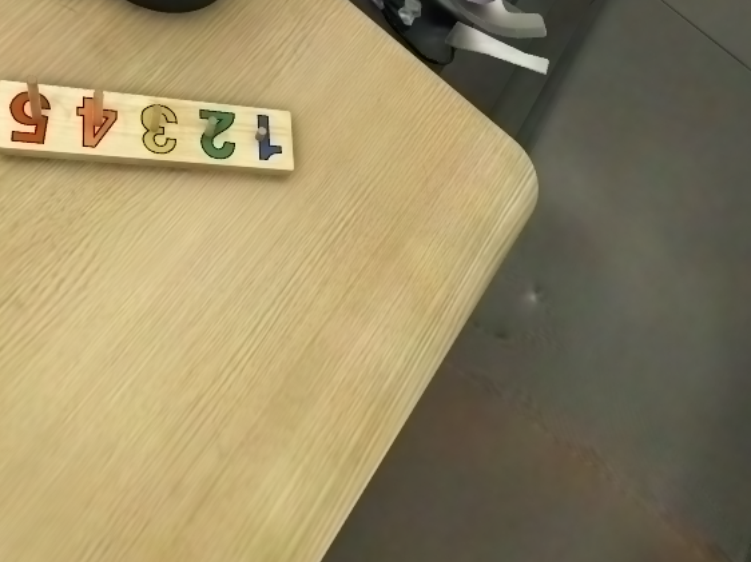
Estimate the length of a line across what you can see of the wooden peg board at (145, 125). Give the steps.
True size ≈ 5.6 cm
Edges: (143, 165), (148, 96)
Size in the image = √((148 - 143)² + (165 - 96)²) = 69 px
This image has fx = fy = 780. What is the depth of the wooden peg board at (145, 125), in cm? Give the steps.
Depth = focal length × true size / size in the image = 780 × 5.6 / 69 = 63.3 cm
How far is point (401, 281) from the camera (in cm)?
66.0
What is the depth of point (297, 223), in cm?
63.8
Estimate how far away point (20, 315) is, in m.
0.541
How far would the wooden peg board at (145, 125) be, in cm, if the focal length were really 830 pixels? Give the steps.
Depth = focal length × true size / size in the image = 830 × 5.6 / 69 = 67.4 cm
